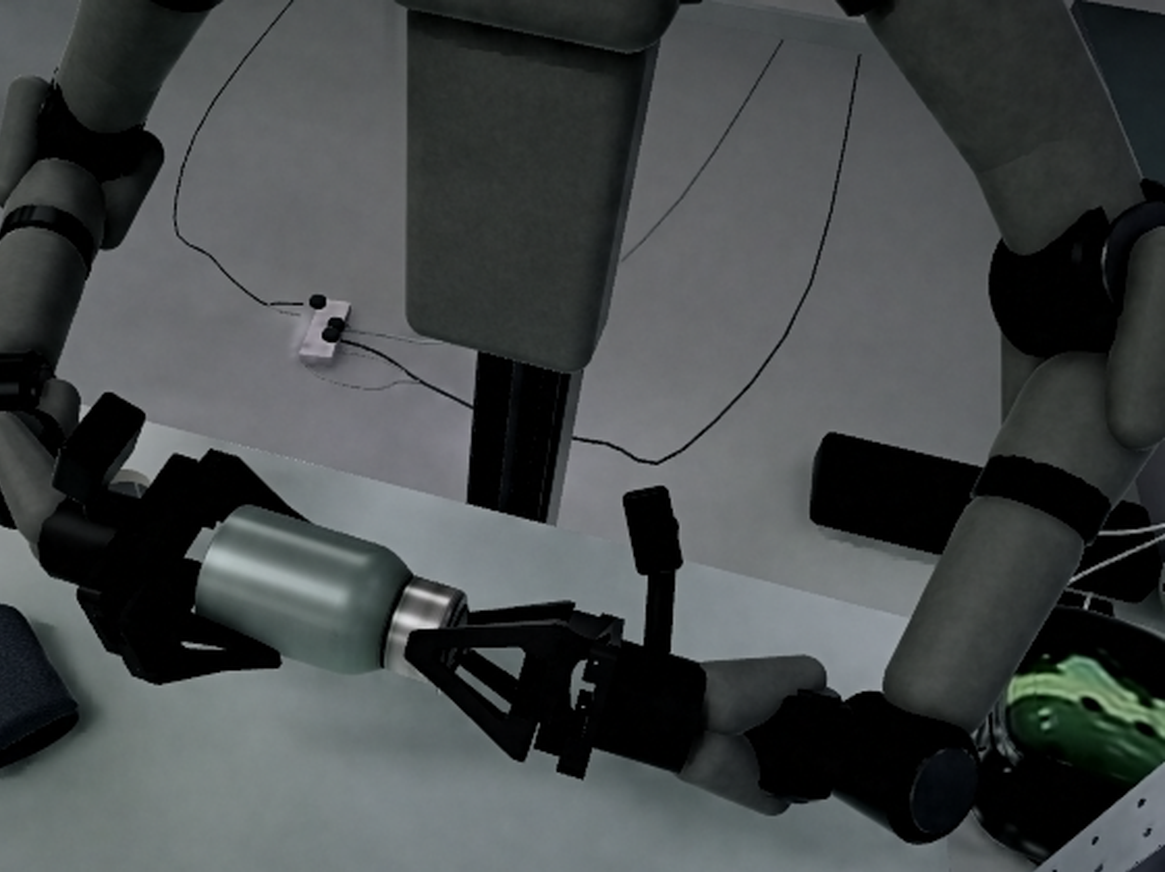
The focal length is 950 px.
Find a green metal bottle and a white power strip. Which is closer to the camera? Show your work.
Green metal bottle: at (248, 592), depth ≈ 47.9 cm
White power strip: at (318, 337), depth ≈ 219.6 cm
Compare the depths: 47.9 < 219.6
Closer: green metal bottle
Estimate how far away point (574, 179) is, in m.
0.685
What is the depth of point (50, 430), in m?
0.554
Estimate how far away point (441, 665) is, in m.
0.469
